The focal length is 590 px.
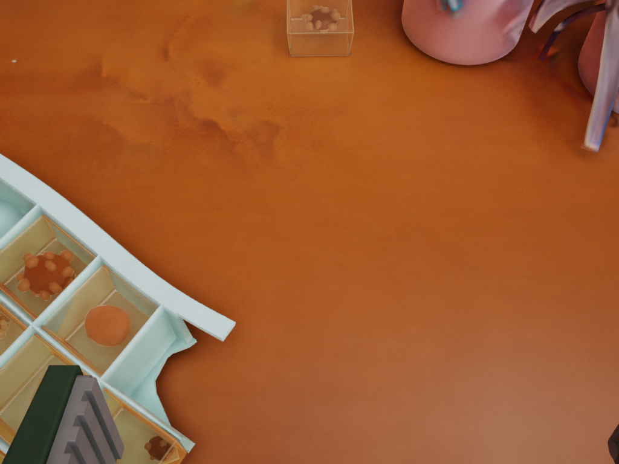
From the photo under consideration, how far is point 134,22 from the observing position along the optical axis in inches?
11.82

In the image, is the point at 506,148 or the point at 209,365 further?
the point at 506,148

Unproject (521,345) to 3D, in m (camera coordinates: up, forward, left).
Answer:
(-0.042, 0.216, -0.078)

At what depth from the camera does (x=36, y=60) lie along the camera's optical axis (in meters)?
0.287

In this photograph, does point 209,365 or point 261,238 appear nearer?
point 209,365

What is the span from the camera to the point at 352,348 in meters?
0.215

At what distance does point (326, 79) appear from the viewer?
0.923 feet

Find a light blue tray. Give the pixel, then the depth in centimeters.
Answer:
(150, 353), 20.0 centimeters

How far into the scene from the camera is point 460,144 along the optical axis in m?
0.262

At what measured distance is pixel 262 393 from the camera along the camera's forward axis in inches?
8.15

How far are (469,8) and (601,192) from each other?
0.097 meters

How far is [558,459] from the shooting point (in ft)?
0.645

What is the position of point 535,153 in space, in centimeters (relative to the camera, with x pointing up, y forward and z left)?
(3.4, 26.0, -9.9)

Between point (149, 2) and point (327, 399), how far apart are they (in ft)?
0.735

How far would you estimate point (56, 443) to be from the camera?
84mm

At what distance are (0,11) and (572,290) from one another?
304 millimetres

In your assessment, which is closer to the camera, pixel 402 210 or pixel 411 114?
pixel 402 210

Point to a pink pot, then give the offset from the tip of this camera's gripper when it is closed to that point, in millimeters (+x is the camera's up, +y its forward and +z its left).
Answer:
(599, 71), offset (86, 130, -109)

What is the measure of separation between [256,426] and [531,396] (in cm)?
9.7
